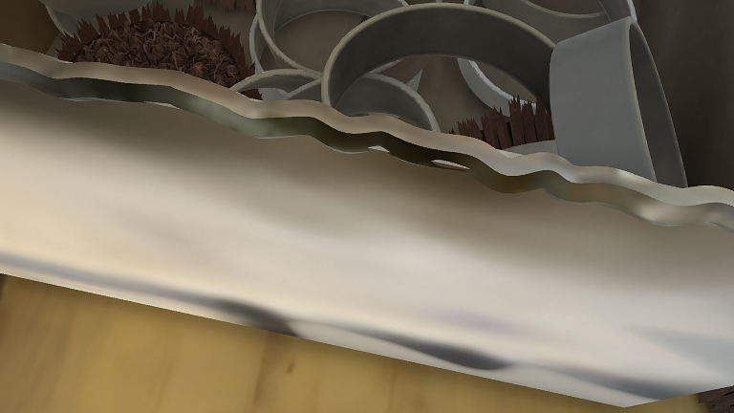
What depth does the camera see the point at (474, 321) at? (in cm) Answer: 17.2 cm.
What depth does the camera see the ring at (422, 25) at? (in cm) Answer: 21.3 cm.
What depth does the camera see the point at (301, 340) at? (in cm) Answer: 25.3 cm.
